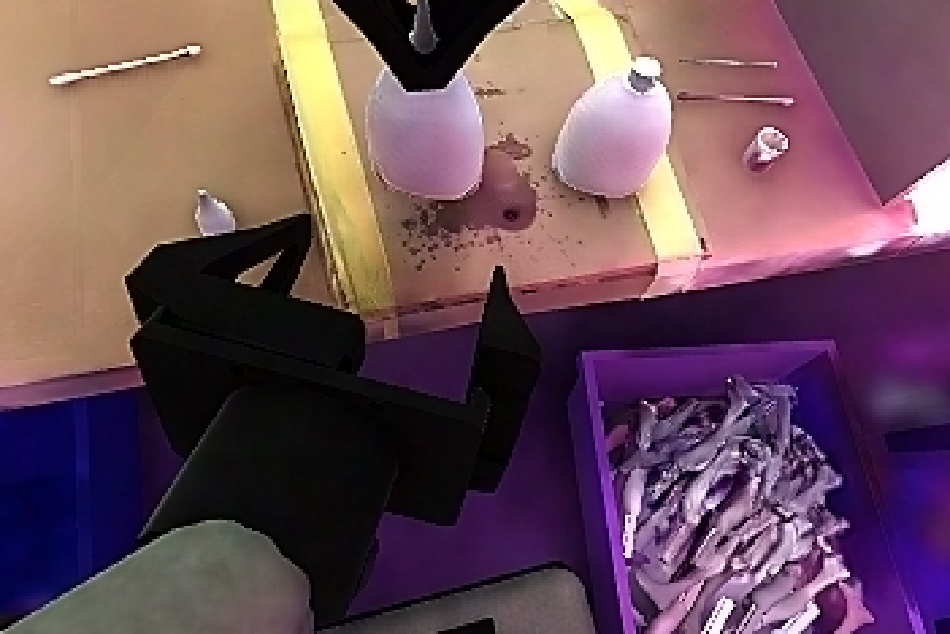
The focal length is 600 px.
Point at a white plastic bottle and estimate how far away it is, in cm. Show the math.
Position in the image: (423, 150)
Edges: (368, 132), (483, 132)
Span in the image = 483 - 368 = 115 px
Physical span ≈ 4.5 cm
Depth = focal length × physical span / span in the image = 600 × 4.5 / 115 = 23.5 cm
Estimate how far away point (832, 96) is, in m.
0.355
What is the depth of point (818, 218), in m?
0.326
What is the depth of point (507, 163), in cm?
30.1
